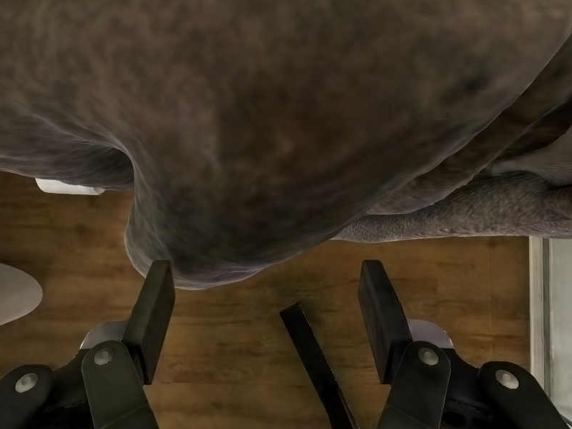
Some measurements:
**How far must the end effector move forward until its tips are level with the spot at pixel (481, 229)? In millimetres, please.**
Close to 45 mm.

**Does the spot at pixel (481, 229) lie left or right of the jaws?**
right

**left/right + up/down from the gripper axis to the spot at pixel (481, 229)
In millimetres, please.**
You'd move 116 mm right and 15 mm down.

